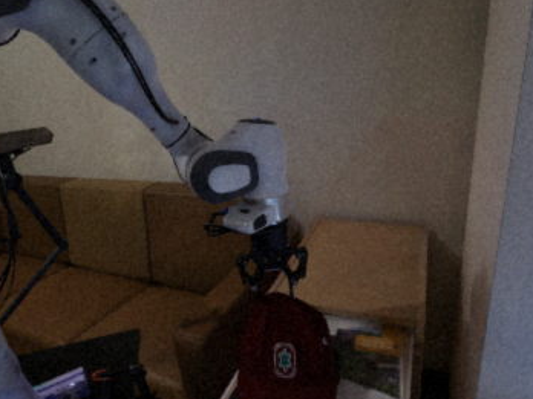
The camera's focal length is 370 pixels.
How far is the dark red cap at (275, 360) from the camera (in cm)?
71.2
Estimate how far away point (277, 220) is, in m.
0.658
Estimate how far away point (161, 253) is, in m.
1.675
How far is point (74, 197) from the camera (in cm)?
188.2
